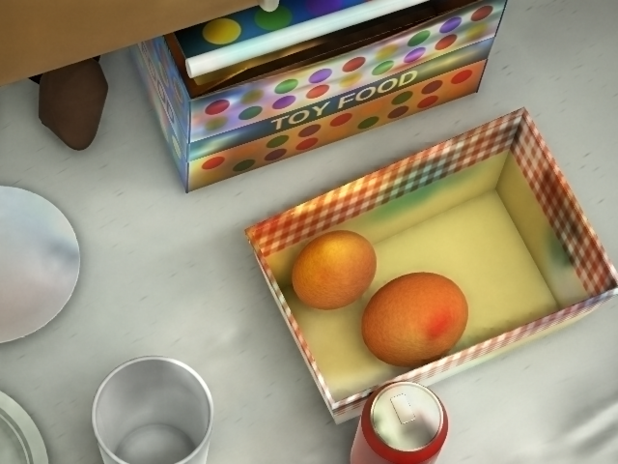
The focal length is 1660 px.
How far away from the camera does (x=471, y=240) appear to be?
143.7cm

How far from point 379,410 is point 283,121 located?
27.7cm

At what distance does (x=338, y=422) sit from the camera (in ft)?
4.444

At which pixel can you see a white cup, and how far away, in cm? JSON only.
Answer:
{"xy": [143, 400], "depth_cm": 127.3}

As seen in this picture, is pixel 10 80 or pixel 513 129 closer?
pixel 10 80

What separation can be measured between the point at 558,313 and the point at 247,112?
0.971ft

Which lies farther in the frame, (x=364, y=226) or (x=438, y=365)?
(x=364, y=226)

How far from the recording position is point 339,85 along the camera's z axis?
4.482ft

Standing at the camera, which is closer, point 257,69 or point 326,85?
point 326,85

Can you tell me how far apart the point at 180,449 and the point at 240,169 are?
26.3 cm

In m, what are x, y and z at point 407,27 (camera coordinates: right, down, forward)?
(0.079, -0.164, 1.336)

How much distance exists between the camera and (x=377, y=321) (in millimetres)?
1321

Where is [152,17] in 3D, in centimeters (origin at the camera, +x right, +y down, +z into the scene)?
(-8.6, -11.7, 90.9)

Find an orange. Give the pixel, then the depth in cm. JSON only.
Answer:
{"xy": [414, 327], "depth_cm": 131.0}

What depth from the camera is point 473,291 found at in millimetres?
1416

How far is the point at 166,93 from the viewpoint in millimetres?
1372

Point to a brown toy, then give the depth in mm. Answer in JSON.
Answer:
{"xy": [63, 90], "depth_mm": 1391}

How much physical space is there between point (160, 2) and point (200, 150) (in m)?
0.480

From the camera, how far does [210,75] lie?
1282 mm

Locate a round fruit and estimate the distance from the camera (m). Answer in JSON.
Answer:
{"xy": [352, 264], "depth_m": 1.325}

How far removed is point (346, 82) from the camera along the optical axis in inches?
53.79
